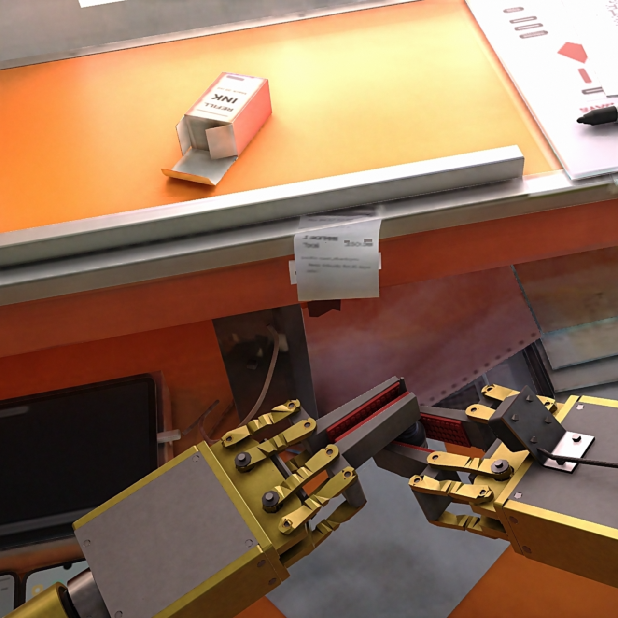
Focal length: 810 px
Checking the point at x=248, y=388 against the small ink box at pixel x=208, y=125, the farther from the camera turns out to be the point at x=248, y=388.
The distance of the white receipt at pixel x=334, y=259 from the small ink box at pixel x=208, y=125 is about 149 millimeters.
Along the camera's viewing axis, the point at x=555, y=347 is 711 millimeters out.
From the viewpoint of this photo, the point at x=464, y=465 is 473 millimeters away.
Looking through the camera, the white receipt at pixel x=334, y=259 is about 537 millimeters away.
